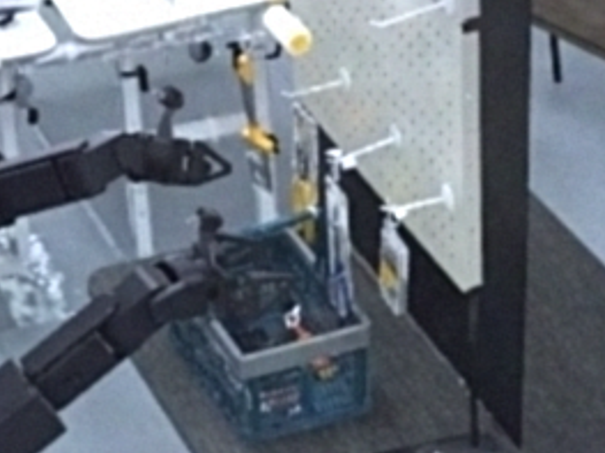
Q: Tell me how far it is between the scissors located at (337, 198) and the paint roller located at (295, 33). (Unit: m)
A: 0.23 metres.
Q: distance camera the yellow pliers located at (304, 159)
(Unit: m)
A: 3.54 metres.
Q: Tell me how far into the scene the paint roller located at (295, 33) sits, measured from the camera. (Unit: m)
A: 3.39 metres.
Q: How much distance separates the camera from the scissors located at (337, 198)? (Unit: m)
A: 3.39 metres.
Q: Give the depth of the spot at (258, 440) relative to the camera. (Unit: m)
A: 3.45 metres.
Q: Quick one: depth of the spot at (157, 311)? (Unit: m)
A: 3.14 metres.
